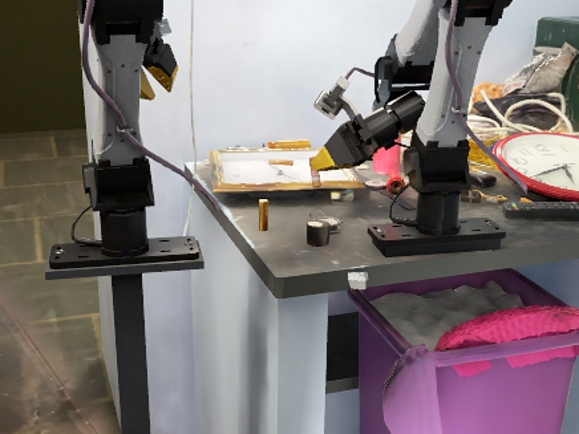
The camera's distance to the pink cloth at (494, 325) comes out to 48 inches.
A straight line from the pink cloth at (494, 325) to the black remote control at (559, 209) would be 9 inches long.
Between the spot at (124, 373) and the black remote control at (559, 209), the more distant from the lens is the black remote control at (559, 209).
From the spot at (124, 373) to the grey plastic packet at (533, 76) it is 43 inches.
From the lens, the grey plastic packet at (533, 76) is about 66 inches away.
